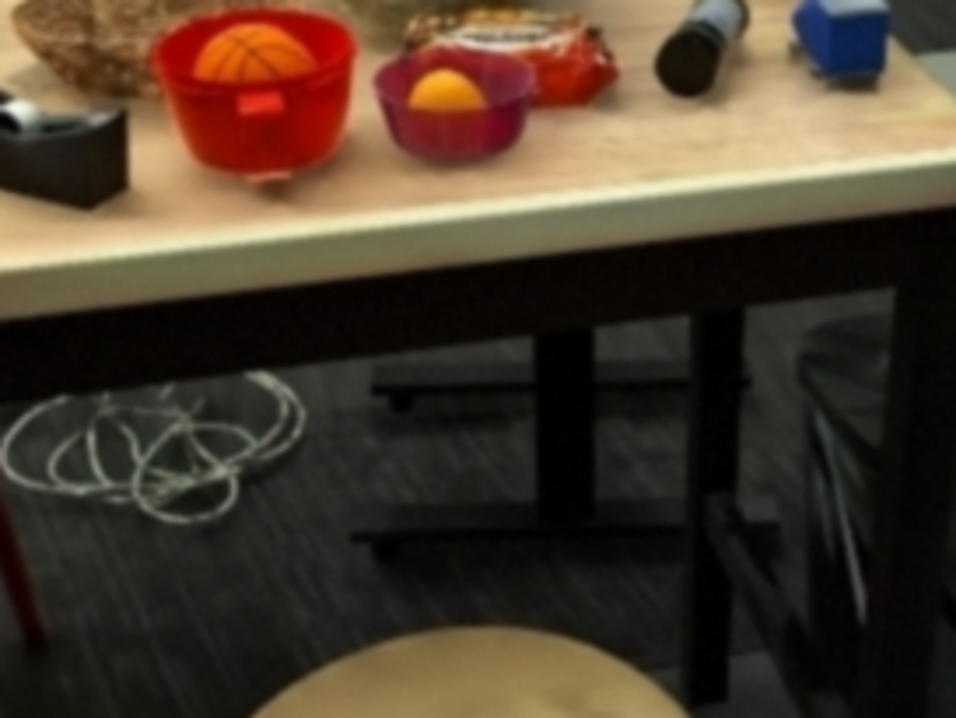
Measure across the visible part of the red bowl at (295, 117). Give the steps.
Physical size ≈ 12.7 cm
Opposite edges: (164, 96), (350, 96)
Apparent size = 350 - 164 = 186 px
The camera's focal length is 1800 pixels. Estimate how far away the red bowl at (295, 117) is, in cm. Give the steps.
Distance from the camera = focal length · physical size / apparent size = 1800 · 12.7 / 186 = 122.9 cm
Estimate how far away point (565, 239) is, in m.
1.255
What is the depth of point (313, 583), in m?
2.484
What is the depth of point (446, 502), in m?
2.644
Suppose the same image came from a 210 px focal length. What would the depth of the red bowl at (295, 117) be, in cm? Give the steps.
Distance from the camera = focal length · physical size / apparent size = 210 · 12.7 / 186 = 14.3 cm
